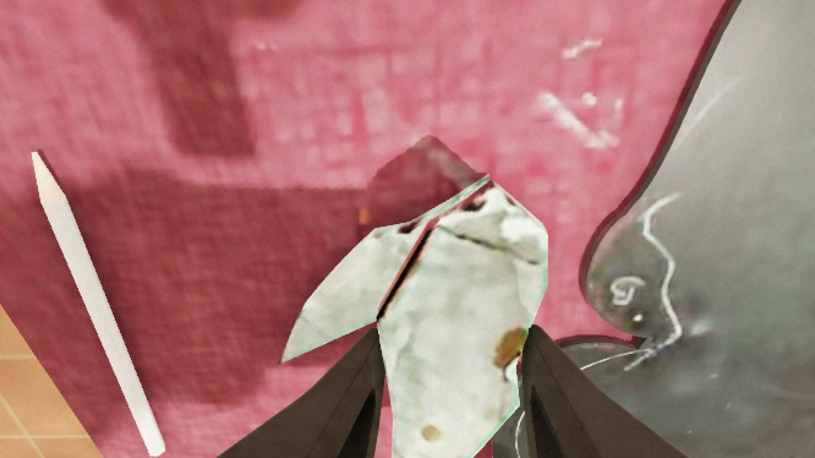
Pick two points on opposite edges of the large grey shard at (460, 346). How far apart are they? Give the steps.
True size ≈ 3.6 cm
Edges: (378, 327), (517, 360)
Apparent size = √((517 - 378)² + (360 - 327)²) = 143 px
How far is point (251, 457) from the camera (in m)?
0.060
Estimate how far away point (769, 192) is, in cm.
12.5
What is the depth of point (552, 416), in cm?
8.1
